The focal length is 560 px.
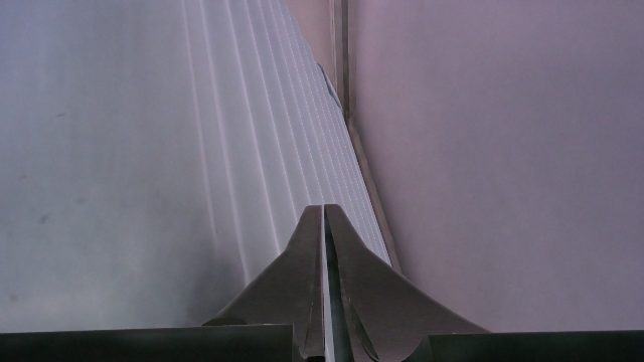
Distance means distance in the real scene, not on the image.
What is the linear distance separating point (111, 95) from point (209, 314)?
0.056 m

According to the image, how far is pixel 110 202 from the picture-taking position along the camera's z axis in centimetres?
11.4

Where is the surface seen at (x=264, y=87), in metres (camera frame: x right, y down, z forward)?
(-0.027, -0.043, 0.258)

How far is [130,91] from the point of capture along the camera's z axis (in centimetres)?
13.4

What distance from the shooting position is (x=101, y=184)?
11.6 centimetres

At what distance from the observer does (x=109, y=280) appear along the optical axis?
11.1cm

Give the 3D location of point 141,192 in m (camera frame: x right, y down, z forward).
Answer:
(-0.038, 0.002, 0.118)

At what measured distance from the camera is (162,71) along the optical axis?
0.476 feet

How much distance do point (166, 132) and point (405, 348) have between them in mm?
90

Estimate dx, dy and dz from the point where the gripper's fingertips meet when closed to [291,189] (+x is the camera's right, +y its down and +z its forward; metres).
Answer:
(-0.015, -0.002, 0.103)

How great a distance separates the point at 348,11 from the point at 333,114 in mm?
258

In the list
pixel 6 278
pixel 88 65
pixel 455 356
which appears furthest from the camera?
pixel 88 65

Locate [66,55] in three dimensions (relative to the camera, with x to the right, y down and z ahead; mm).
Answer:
(-62, -31, 137)

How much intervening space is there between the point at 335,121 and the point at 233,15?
254 mm

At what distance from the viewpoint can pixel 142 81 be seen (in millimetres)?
138

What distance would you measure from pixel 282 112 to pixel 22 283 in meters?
0.186

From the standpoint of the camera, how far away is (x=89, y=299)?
110 millimetres

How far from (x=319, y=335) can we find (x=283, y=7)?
43.3cm

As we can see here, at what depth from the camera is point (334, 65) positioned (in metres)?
0.808

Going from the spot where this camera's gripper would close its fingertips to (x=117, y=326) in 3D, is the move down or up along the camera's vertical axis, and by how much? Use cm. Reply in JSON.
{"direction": "down", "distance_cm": 2.3}

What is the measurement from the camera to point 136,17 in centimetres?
15.2

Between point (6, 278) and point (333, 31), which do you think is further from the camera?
point (333, 31)

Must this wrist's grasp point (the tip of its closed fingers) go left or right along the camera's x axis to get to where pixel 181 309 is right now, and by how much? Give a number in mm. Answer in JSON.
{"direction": "left", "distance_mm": 31}

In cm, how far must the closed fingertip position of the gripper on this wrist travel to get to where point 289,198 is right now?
8.0

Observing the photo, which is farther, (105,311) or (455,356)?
(105,311)

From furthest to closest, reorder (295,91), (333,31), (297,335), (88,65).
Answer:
(333,31)
(295,91)
(88,65)
(297,335)

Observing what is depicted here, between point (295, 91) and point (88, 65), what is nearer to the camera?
point (88, 65)
